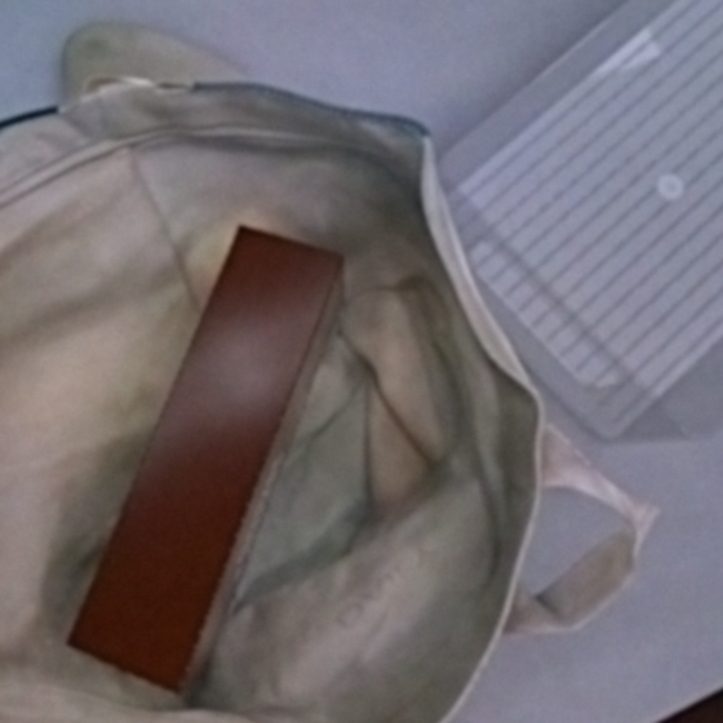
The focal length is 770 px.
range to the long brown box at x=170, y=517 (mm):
296
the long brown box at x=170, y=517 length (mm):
180
